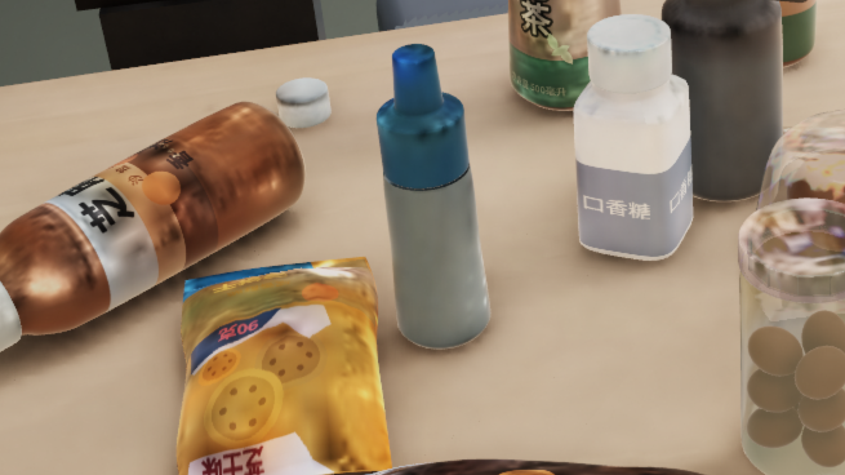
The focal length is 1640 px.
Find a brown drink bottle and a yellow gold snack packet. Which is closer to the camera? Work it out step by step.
Brown drink bottle: pixel (119, 260), depth: about 75.7 cm
Yellow gold snack packet: pixel (280, 378), depth: about 68.4 cm
Comparison: 68.4 < 75.7
Closer to the camera: yellow gold snack packet
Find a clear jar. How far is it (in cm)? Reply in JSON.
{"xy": [796, 414], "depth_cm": 62.7}
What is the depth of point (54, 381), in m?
0.742
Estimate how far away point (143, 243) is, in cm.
76.4
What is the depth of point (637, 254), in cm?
78.5
